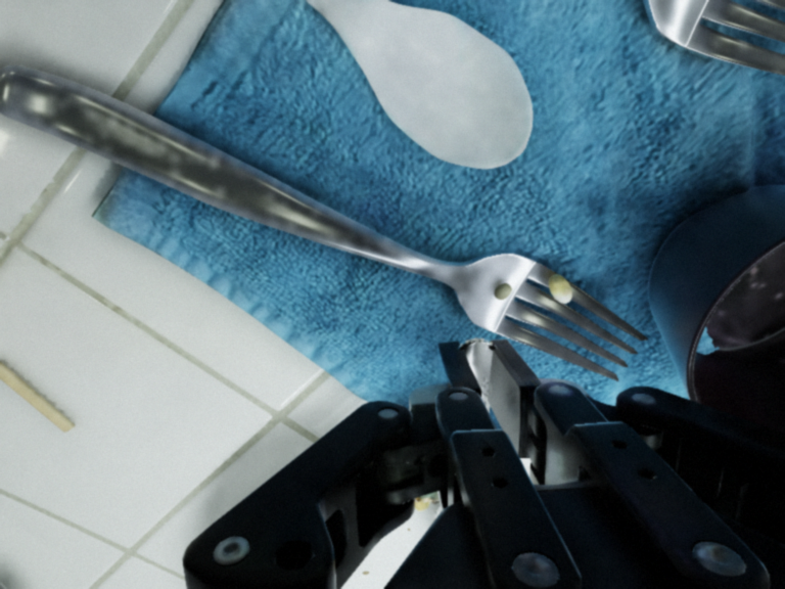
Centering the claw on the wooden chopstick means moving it 16.8 cm left and 1.0 cm down.
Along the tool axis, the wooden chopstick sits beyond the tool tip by 2.2 cm.
